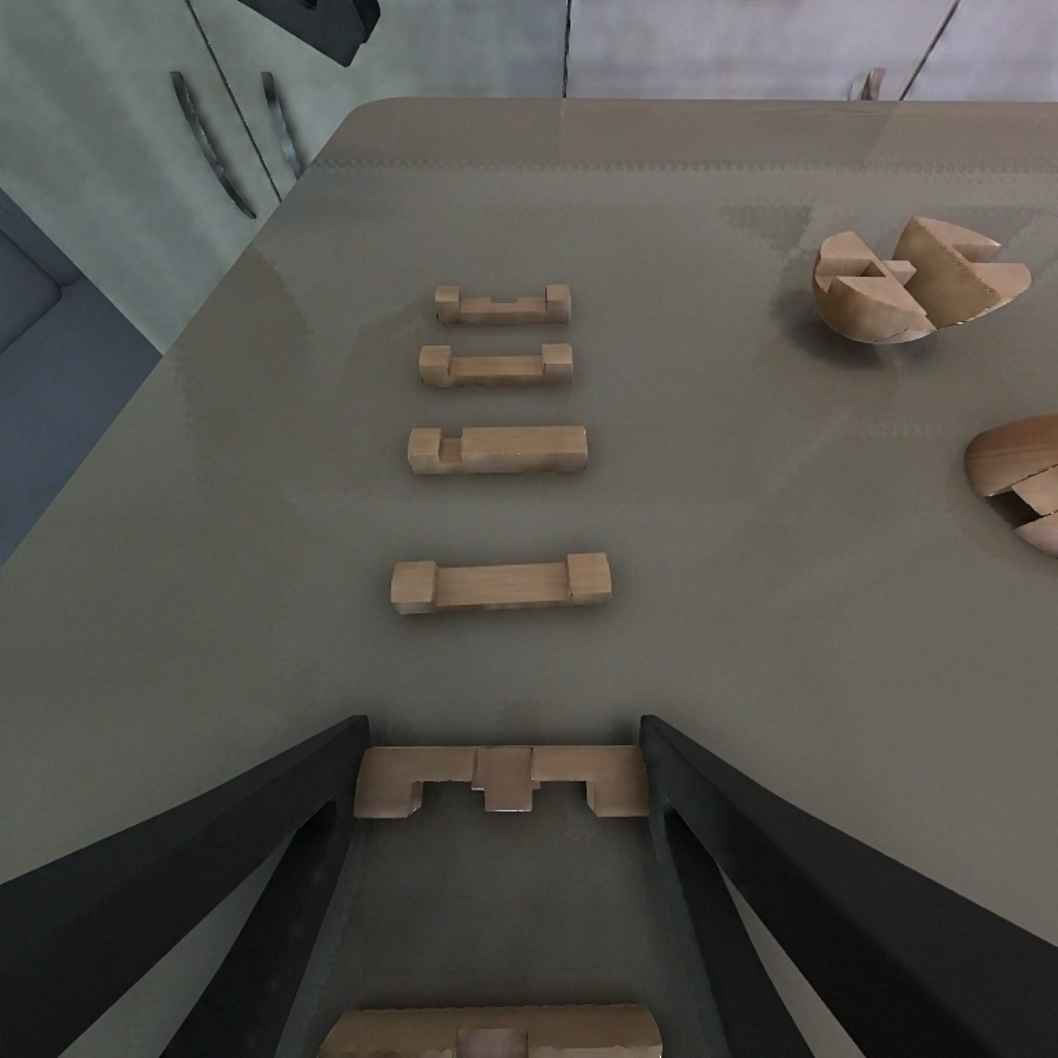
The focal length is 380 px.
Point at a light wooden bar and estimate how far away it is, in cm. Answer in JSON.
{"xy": [528, 455], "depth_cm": 11.8}
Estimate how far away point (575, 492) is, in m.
0.123
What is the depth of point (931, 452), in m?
0.130
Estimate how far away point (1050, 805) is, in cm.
8.3
